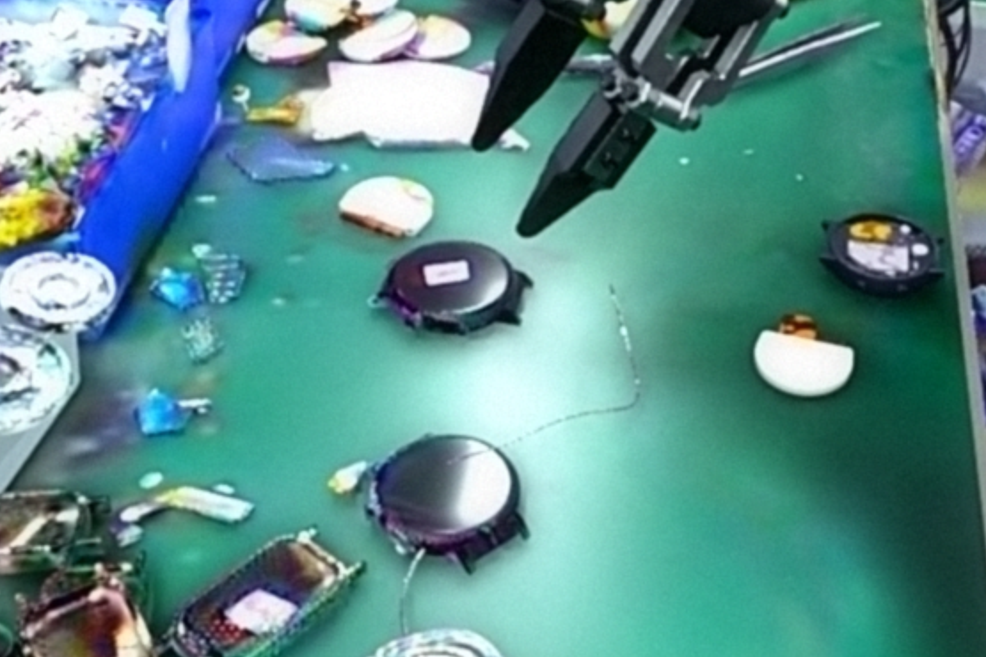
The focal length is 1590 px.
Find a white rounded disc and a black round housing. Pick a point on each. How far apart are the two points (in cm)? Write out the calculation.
White rounded disc: at (262, 45), depth: about 69.3 cm
Black round housing: at (473, 297), depth: about 55.9 cm
Difference across the image: about 14.9 cm
Depth difference = 69.3 - 55.9 = 13.4 cm
Straight-line distance = sqrt(difference across the image^2 + depth difference^2) = sqrt(14.9^2 + 13.4^2) = 20.0 cm
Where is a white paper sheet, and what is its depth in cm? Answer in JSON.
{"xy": [391, 89], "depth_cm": 67.4}
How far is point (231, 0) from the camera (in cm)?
68.0
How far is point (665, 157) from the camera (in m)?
0.653
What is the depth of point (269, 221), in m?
0.606
